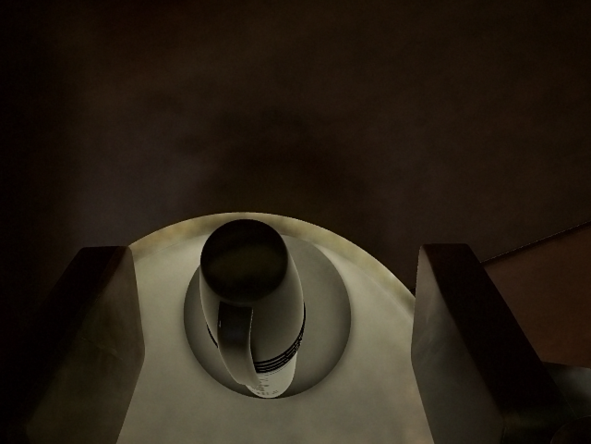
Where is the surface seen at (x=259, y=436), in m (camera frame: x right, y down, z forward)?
(-0.012, 0.069, 0.191)

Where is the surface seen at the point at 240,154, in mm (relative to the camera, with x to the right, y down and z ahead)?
(-20, -25, 214)

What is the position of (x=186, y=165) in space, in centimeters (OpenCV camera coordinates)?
(-4.0, -2.1, 21.4)

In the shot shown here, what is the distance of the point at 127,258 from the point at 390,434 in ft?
0.331

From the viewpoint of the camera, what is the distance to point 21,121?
8.34 inches

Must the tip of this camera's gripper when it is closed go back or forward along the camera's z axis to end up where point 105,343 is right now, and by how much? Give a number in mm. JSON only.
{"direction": "back", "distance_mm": 20}

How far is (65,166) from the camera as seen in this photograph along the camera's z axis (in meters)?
0.214

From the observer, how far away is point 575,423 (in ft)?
0.155

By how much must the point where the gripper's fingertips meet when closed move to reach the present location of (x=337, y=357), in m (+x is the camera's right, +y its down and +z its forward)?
(0.018, 0.037, 0.121)

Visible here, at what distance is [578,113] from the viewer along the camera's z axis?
0.214m

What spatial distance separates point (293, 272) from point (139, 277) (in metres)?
0.052

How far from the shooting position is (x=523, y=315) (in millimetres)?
222

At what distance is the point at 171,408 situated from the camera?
0.587 feet

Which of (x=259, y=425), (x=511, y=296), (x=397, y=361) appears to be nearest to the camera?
(x=397, y=361)

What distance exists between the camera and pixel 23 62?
210mm

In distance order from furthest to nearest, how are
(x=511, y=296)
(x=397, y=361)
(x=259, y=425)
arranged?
(x=511, y=296) > (x=259, y=425) > (x=397, y=361)

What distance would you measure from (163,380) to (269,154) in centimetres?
8.6

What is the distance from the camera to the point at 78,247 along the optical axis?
0.217 meters

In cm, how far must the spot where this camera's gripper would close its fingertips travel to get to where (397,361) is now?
7.4

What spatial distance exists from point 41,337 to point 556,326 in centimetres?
20.5

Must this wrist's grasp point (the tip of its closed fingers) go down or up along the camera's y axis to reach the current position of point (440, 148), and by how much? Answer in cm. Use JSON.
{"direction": "up", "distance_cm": 3.9}

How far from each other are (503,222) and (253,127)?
9.9 centimetres

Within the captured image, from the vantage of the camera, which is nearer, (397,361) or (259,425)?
(397,361)

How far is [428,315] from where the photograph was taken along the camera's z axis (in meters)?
0.080

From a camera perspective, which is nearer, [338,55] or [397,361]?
[397,361]

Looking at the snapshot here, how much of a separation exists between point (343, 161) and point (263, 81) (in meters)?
0.041
